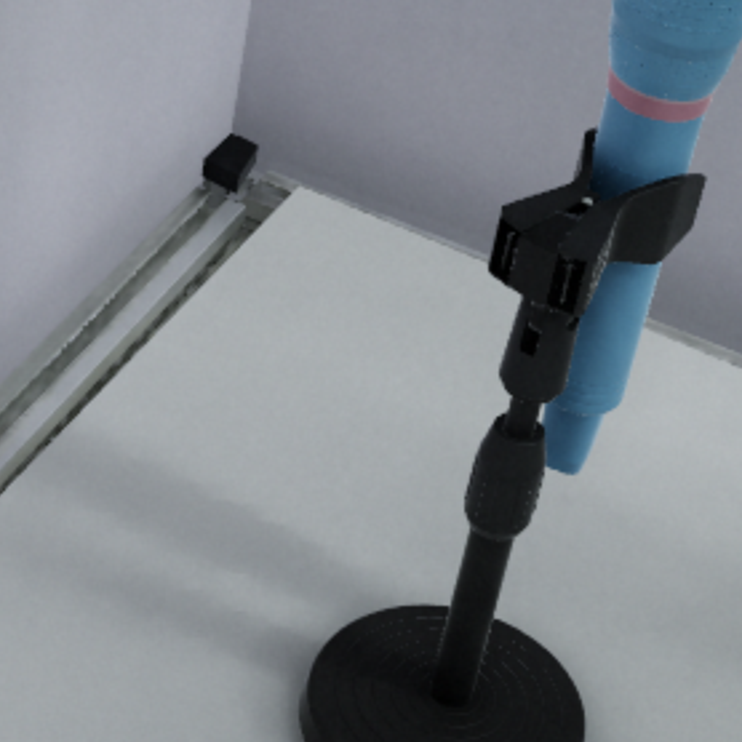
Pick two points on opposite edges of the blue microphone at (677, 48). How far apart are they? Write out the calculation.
Physical size: about 4.2 cm
Endpoints: (608, 37), (733, 57)
Size in pixels = sqrt((733 - 608)^2 + (57 - 37)^2) = 127 px
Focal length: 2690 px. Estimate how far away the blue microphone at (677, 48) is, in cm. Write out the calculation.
Depth = focal length * physical size / size in pixels = 2690 * 4.2 / 127 = 89.0 cm
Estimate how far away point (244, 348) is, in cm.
120.1
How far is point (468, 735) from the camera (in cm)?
101.5
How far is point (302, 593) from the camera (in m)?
1.083
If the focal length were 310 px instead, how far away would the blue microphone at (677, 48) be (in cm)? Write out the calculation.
Depth = focal length * physical size / size in pixels = 310 * 4.2 / 127 = 10.3 cm
